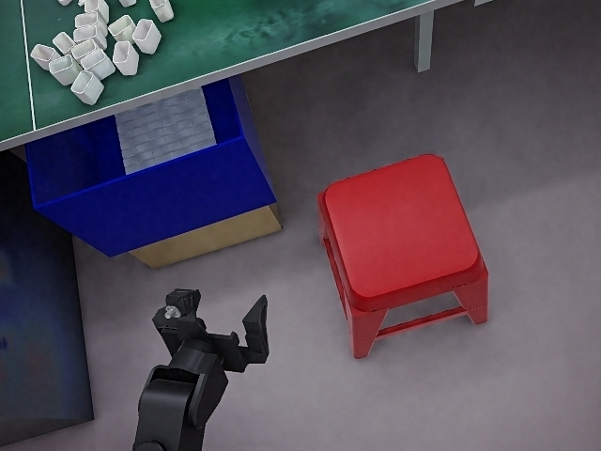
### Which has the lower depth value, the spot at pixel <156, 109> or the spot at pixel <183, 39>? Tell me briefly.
The spot at pixel <183, 39>, it seems.

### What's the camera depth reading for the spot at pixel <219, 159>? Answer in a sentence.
It's roughly 1.25 m from the lens.

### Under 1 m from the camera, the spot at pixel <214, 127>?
No.

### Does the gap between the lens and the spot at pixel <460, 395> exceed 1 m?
Yes.

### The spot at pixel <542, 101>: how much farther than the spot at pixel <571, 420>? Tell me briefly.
About 0.30 m.

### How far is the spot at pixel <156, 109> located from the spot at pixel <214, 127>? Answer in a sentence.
It comes to 0.17 m.

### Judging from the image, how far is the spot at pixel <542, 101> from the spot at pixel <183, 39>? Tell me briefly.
Best guess: 1.17 m.

